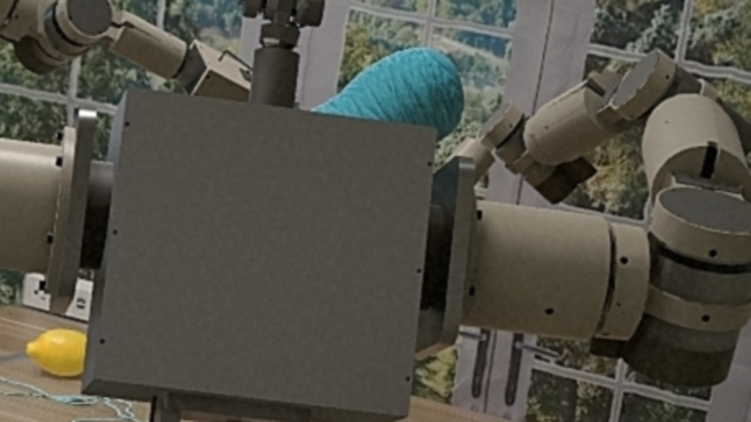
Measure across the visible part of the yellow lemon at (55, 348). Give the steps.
Physical size ≈ 5.4 cm
Endpoints: (53, 374), (57, 330)
Size in pixels = √((57 - 53)² + (374 - 330)²) = 44 px
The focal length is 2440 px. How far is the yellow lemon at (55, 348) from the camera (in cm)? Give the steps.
Distance from the camera = focal length · physical size / size in pixels = 2440 · 5.4 / 44 = 299.5 cm
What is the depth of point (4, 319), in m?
3.32
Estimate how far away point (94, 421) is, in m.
2.80
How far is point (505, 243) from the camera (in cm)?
224.3
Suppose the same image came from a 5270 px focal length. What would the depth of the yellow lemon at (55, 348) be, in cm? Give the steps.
Distance from the camera = focal length · physical size / size in pixels = 5270 · 5.4 / 44 = 646.8 cm
